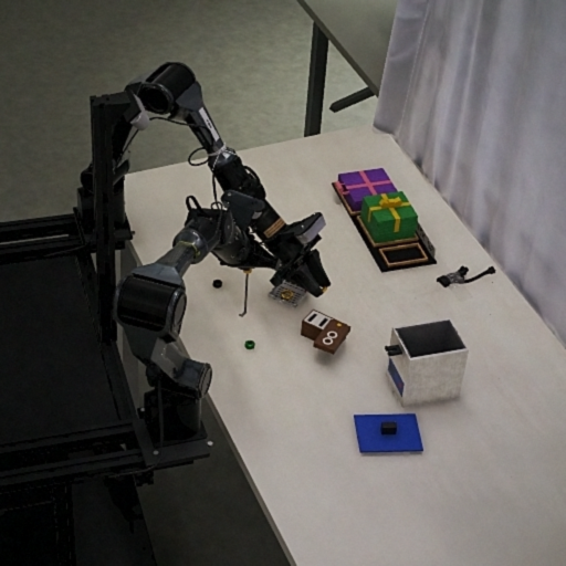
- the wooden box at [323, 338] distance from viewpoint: 249 cm.
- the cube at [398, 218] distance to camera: 275 cm.
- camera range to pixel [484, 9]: 261 cm.
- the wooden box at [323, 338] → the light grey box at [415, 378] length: 20 cm.
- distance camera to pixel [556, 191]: 250 cm.
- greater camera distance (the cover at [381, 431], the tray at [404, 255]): The tray.
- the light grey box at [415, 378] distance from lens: 239 cm.
